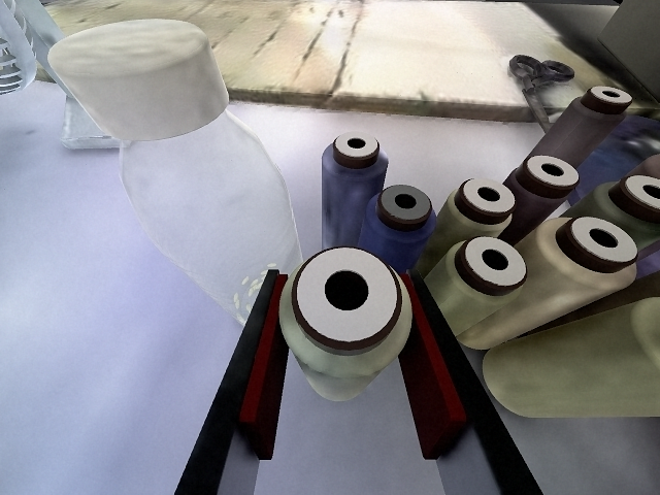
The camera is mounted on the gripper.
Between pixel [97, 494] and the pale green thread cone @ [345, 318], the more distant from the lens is pixel [97, 494].
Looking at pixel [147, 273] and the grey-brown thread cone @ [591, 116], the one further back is pixel [147, 273].
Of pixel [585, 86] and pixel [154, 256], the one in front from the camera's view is pixel [154, 256].
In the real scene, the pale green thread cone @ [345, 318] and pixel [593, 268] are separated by 118 mm, point to point.
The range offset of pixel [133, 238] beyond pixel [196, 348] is 61 mm.
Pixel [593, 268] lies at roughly 102 mm from the camera.
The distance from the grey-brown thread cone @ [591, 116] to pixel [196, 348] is 341 mm.
